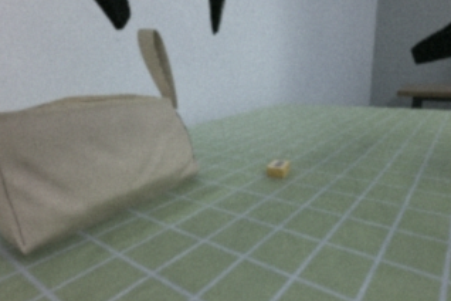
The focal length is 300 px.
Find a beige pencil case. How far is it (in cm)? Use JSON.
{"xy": [14, 159], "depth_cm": 21.0}
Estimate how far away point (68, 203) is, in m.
0.227
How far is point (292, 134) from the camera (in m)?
0.600
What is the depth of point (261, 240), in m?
0.234
